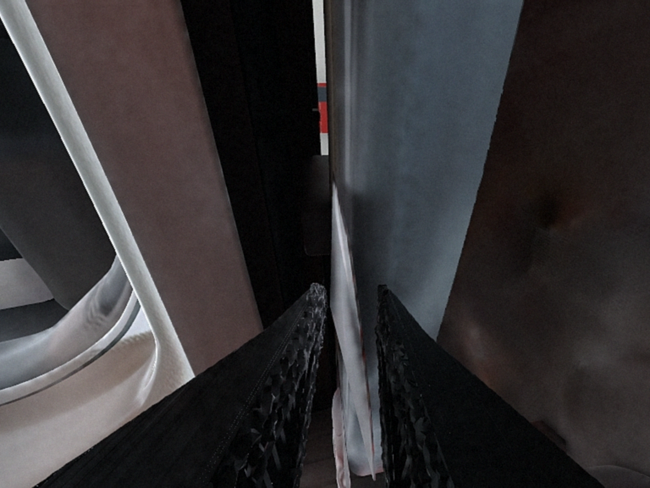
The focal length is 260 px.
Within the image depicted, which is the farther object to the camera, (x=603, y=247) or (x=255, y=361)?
(x=603, y=247)

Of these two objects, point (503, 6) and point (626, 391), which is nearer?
point (503, 6)

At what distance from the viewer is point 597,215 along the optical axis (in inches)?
12.98

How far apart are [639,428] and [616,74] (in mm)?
473

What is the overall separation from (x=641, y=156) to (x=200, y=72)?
478mm

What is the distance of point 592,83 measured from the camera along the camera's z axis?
324 millimetres

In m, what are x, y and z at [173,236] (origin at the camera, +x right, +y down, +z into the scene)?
(-0.086, -0.004, 0.168)

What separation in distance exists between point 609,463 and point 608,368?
5.83 inches

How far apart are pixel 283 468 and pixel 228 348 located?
17.4 cm

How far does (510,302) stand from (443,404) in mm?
629

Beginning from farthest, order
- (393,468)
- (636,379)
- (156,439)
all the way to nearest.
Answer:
(636,379)
(393,468)
(156,439)

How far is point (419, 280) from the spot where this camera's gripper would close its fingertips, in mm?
32

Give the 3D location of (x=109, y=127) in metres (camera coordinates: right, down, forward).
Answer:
(-0.095, -0.053, 0.133)

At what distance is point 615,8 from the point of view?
0.955ft

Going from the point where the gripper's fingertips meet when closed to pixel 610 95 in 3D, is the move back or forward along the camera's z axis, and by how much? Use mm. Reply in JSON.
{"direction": "forward", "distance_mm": 204}

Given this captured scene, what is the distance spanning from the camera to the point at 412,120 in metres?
0.077

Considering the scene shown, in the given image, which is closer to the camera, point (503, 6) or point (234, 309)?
point (503, 6)

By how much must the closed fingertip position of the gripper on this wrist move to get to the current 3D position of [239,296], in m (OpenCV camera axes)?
(-0.075, 0.021, 0.116)

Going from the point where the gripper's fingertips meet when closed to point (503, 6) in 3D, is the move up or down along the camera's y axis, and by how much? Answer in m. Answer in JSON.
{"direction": "up", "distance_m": 0.085}

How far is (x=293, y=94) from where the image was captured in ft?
1.257

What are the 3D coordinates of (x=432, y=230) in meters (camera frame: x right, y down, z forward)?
(0.043, -0.005, 0.096)

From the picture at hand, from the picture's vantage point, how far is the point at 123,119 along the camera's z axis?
13.5 cm

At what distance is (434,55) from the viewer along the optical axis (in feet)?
0.227

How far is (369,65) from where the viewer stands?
7.5 cm

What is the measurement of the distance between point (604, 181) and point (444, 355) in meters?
0.471

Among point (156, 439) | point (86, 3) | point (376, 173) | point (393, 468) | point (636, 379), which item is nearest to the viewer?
point (156, 439)

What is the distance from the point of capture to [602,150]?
318 mm
